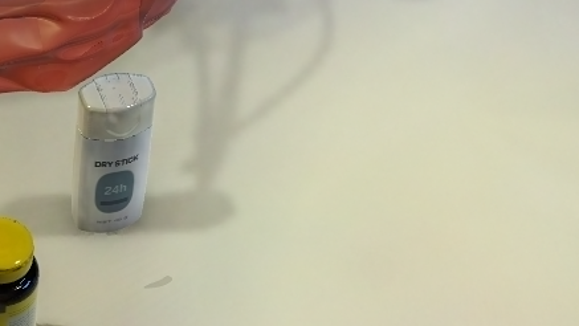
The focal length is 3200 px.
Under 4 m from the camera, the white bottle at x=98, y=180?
yes

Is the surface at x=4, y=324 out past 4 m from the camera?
no

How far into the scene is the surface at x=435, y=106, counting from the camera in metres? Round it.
roughly 2.1 m

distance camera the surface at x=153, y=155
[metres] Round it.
roughly 2.1 m

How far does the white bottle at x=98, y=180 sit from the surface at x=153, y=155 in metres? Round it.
roughly 0.1 m

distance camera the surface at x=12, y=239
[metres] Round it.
roughly 1.9 m

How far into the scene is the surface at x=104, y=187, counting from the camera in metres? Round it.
roughly 2.0 m

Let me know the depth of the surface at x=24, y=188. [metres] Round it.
roughly 2.0 m

